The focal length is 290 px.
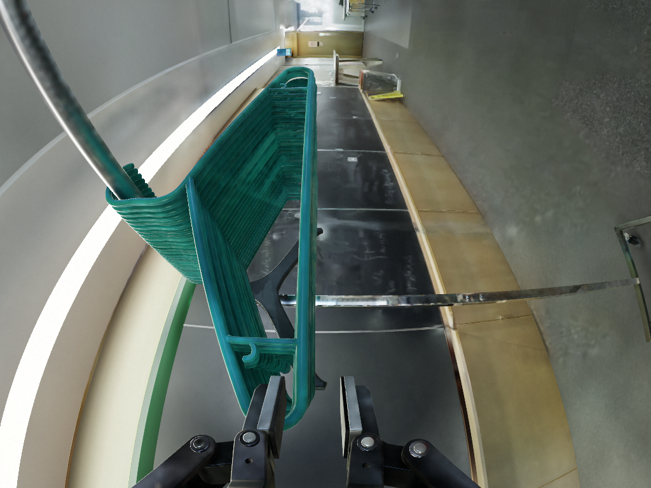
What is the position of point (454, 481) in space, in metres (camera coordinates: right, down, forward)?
(0.042, 0.076, 0.063)

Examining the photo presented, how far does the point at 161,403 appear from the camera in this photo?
1133 mm

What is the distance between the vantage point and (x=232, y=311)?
0.247m

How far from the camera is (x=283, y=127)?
0.380 metres

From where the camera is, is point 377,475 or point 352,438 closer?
point 377,475

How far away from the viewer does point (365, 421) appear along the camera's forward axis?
101 mm

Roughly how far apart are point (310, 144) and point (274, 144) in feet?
0.474

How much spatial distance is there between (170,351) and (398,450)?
5.353 feet

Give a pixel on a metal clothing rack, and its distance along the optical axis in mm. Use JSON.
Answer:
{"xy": [95, 152], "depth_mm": 198}

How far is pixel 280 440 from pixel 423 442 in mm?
61

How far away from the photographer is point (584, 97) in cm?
91.6

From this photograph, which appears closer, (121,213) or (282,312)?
(121,213)

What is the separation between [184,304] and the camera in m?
1.576

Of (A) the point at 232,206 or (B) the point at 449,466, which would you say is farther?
(A) the point at 232,206

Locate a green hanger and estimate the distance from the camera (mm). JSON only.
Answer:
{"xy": [219, 329], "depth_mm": 185}

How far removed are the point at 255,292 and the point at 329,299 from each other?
165 mm

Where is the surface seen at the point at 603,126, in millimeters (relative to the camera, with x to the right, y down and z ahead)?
(1360, -578, 839)

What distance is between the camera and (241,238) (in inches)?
15.86

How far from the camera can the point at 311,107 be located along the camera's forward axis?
0.299m
